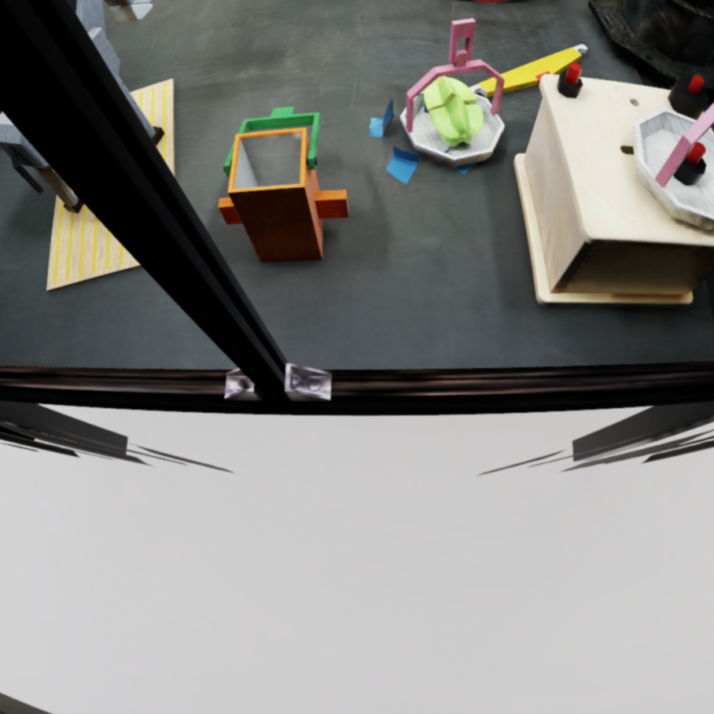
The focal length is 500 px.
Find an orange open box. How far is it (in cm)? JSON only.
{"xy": [279, 200], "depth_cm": 33.1}
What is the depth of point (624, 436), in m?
0.738
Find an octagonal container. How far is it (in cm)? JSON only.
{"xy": [664, 141], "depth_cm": 26.7}
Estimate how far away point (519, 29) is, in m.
0.473
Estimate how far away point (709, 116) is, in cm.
19.0
